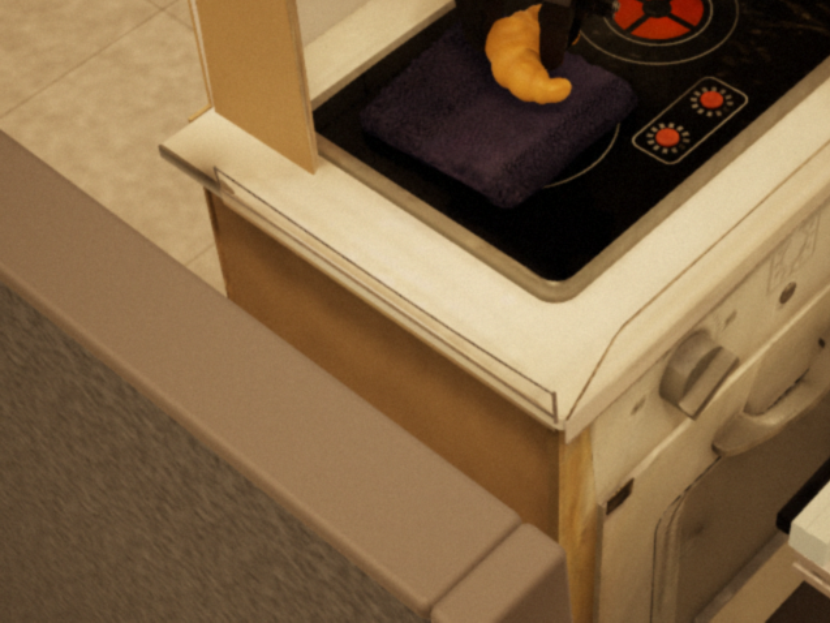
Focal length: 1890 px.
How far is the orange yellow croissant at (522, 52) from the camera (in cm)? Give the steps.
Actual span ≈ 4.8 cm
Endpoints: (509, 17), (541, 104)
Apparent span = √((541 − 509)² + (104 − 17)²) = 93 px
Distance from the camera = focal length × actual span / apparent span = 1890 × 4.8 / 93 = 97.5 cm
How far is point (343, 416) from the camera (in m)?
0.59
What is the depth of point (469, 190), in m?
0.95
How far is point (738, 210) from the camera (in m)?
0.94
